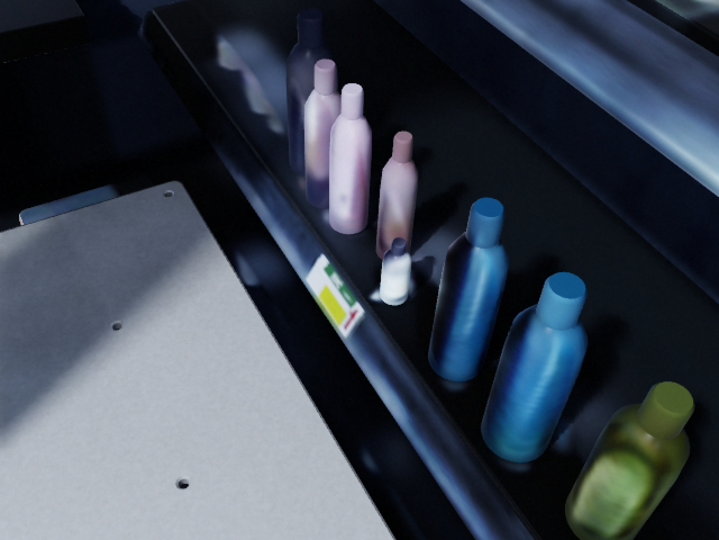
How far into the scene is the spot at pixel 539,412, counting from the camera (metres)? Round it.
Around 0.55 meters.
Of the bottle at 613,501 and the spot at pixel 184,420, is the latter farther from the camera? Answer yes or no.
Yes
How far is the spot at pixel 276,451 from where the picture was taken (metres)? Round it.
The spot at pixel 276,451 sits about 0.63 meters away.
